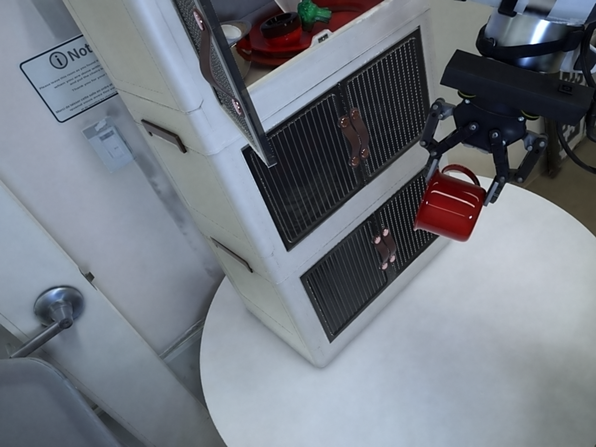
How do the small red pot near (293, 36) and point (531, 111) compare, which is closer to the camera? point (531, 111)
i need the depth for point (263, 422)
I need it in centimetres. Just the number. 86.5
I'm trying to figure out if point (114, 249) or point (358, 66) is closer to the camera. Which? point (358, 66)
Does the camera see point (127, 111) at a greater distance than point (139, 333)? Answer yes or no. No
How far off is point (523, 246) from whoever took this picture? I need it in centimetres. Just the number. 98.6
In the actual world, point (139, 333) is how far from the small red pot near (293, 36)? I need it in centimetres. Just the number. 88.3
